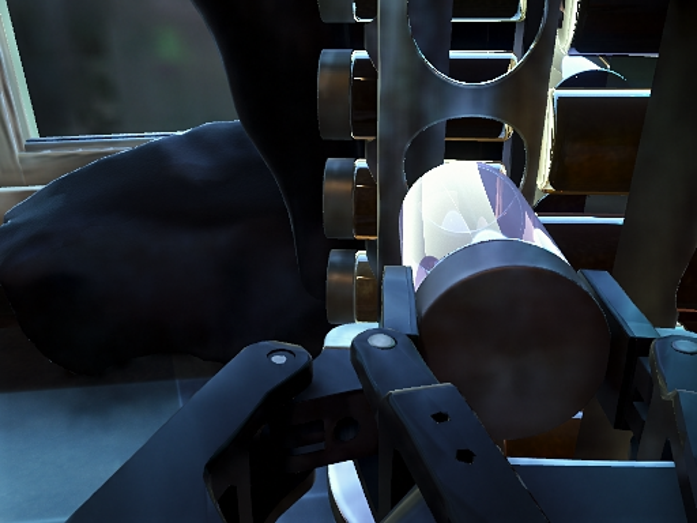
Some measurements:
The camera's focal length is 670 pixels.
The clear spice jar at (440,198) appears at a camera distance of 7 inches.
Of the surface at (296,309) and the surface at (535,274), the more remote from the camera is the surface at (296,309).
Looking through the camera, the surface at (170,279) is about 20 inches away.
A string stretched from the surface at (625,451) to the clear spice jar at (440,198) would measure 8 inches.
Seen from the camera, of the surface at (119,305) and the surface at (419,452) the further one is the surface at (119,305).
